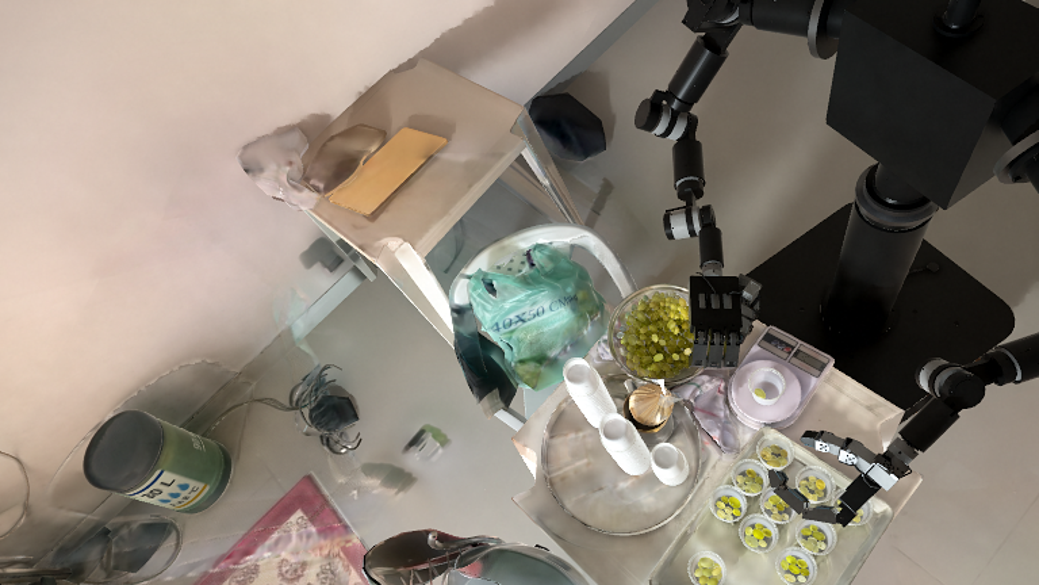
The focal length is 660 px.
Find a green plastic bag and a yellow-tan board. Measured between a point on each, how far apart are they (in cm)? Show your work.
Green plastic bag: at (516, 321), depth ≈ 183.7 cm
Yellow-tan board: at (390, 165), depth ≈ 218.1 cm
Offset across the image ≈ 65.0 cm
Depth offset = 218.1 - 183.7 = 34.4 cm
Distance = √(offset across the image² + depth offset²) = √(65.0² + 34.4²) = 73.5 cm
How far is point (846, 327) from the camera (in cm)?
182.8
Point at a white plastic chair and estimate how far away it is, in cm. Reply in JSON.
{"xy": [517, 247], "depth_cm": 192.1}
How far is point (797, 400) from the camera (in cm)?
145.0
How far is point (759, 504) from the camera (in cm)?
141.4
